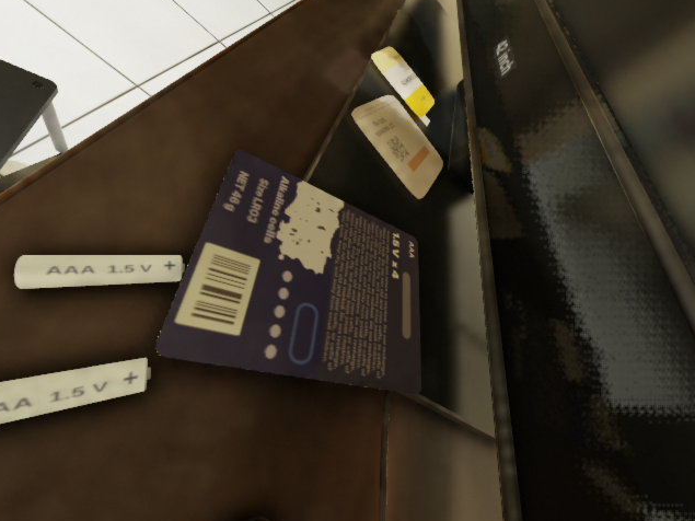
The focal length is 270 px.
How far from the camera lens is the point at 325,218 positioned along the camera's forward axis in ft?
0.436

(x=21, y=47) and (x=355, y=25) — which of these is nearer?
(x=355, y=25)

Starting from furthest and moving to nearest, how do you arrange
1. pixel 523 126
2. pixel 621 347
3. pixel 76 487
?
pixel 523 126
pixel 621 347
pixel 76 487

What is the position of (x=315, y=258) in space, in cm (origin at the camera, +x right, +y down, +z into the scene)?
(-1.5, -0.2, 12.3)

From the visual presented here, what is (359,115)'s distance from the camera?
0.191 metres

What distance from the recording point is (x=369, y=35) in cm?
26.7

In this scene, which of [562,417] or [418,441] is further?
[418,441]

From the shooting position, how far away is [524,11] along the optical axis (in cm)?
23.6

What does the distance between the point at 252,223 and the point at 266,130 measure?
0.079 m

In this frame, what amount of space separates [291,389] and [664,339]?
5.60 inches

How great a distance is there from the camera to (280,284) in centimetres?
11.0

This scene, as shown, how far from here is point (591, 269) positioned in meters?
0.130

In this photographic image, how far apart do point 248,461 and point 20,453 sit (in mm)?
66

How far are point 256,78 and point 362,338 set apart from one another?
0.554ft

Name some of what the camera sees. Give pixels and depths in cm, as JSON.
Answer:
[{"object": "blue battery packet", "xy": [297, 291], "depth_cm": 11.3}, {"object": "white battery", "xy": [106, 378], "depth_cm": 8.2}, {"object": "yellow medicine packet", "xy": [404, 80], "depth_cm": 24.3}]

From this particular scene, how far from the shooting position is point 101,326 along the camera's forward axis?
9.2 centimetres

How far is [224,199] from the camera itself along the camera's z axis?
0.105m

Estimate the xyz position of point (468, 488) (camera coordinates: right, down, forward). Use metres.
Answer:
(0.068, 0.129, 0.172)
